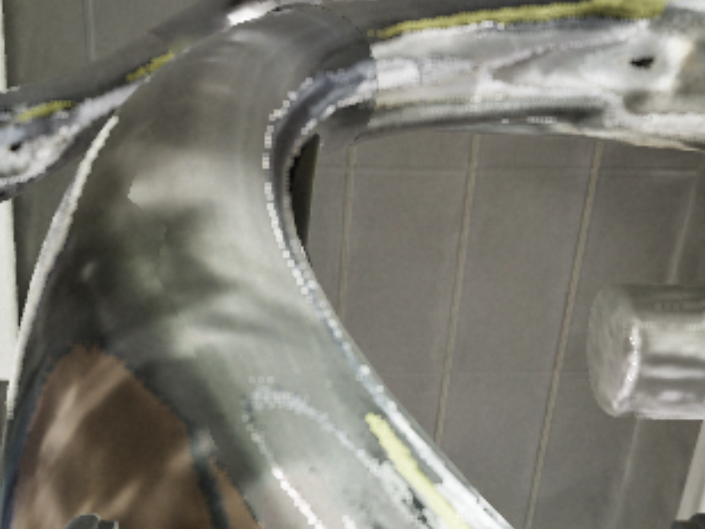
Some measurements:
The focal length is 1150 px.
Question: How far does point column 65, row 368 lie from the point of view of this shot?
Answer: The distance between the lens and point column 65, row 368 is 9.9 cm.

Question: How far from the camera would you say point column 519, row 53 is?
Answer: From the lens, point column 519, row 53 is about 25.4 cm away.

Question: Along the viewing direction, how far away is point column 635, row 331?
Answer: The range from the camera to point column 635, row 331 is 34.0 cm.

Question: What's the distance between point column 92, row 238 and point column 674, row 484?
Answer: Point column 92, row 238 and point column 674, row 484 are 41.2 cm apart.

